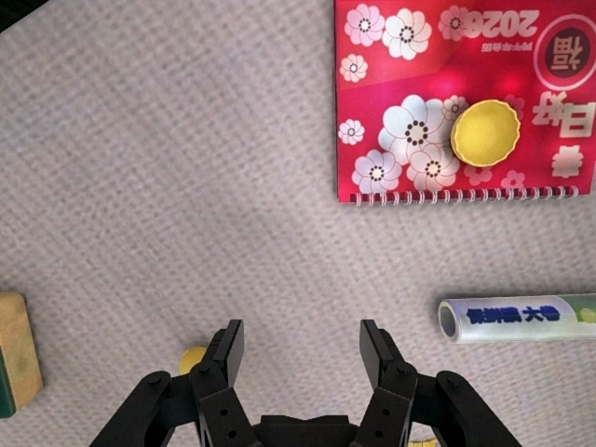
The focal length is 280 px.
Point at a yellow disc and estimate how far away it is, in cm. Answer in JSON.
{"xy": [495, 139], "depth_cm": 22.0}
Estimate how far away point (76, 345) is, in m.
0.281
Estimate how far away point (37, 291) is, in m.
0.269
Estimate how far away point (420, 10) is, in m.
0.205
